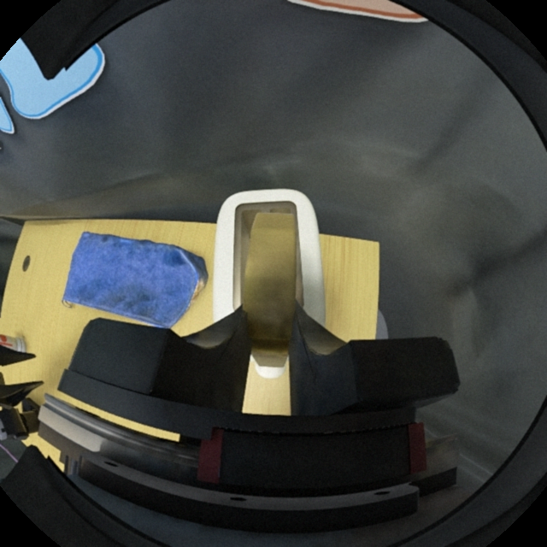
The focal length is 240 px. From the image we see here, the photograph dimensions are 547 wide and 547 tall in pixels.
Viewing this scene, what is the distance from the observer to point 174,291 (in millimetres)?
437

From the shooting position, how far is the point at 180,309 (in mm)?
438

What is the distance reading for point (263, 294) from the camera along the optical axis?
0.367ft

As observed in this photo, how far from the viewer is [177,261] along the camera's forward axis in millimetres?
422

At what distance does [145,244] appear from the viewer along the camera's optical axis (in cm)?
44.2

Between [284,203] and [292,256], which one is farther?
[284,203]

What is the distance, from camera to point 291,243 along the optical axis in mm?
124

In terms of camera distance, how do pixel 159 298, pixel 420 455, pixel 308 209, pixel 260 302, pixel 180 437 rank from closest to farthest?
pixel 420 455
pixel 180 437
pixel 260 302
pixel 308 209
pixel 159 298

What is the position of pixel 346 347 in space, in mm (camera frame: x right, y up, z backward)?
(11, -11, -34)

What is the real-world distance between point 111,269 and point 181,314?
201 millimetres

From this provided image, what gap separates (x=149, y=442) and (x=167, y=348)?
0.053 ft

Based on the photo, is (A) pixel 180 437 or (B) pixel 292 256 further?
(B) pixel 292 256

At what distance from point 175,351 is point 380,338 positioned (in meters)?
1.267

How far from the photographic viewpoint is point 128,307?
44.3 centimetres

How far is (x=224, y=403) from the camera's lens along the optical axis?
0.072 meters

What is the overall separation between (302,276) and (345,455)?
262 mm

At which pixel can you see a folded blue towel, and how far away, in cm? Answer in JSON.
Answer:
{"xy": [108, 270], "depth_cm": 44.4}

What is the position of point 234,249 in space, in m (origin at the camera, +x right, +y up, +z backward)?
(-0.050, 0.030, -0.303)

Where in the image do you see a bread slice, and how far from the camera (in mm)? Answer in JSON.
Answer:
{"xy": [272, 274], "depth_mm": 114}
